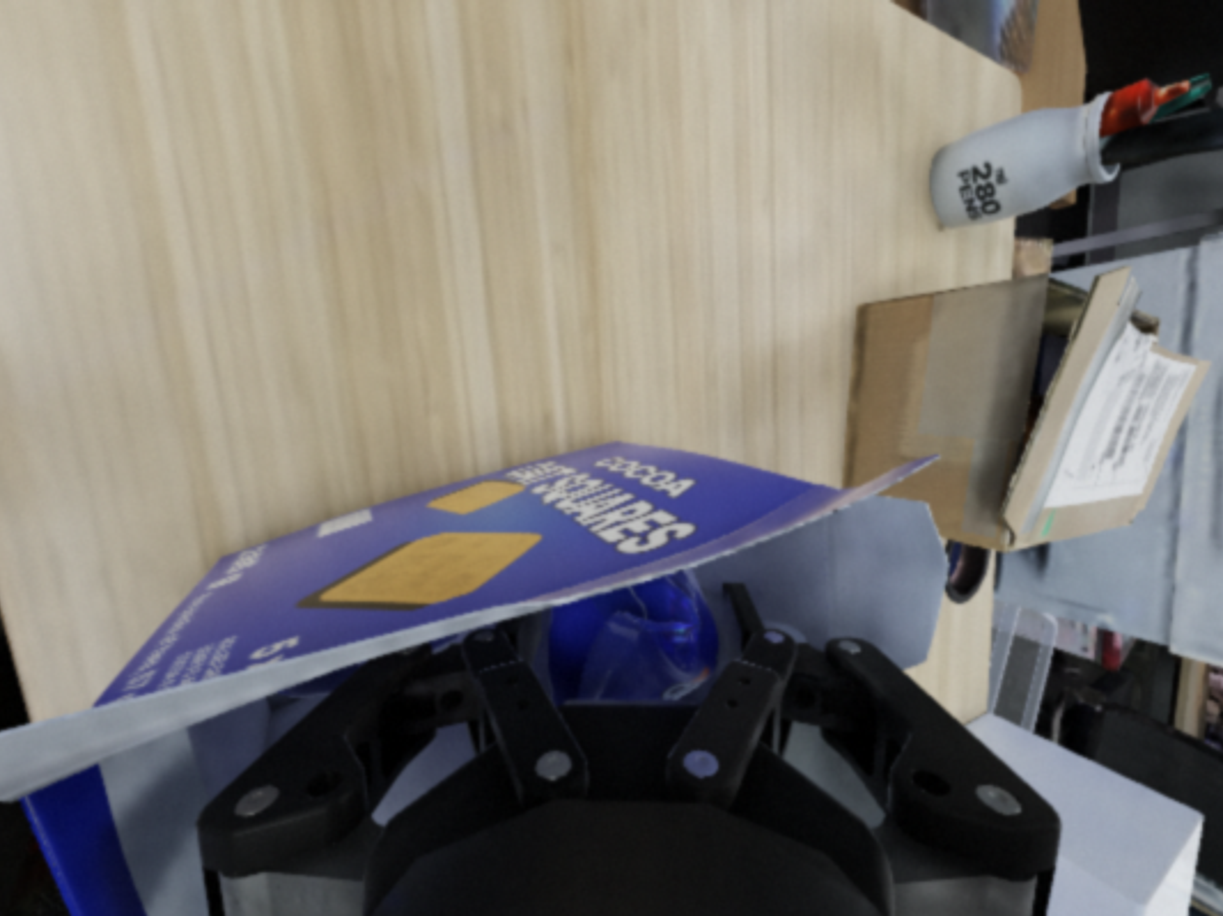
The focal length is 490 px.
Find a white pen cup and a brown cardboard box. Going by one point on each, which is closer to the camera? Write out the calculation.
White pen cup: pixel (974, 161), depth ≈ 36.2 cm
Brown cardboard box: pixel (1031, 448), depth ≈ 25.6 cm
Comparison: 25.6 < 36.2
Answer: brown cardboard box
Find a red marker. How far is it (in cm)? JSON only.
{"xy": [1139, 106], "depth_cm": 29.9}
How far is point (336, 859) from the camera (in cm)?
8.1
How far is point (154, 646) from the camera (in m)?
0.112
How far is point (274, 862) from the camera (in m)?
0.079
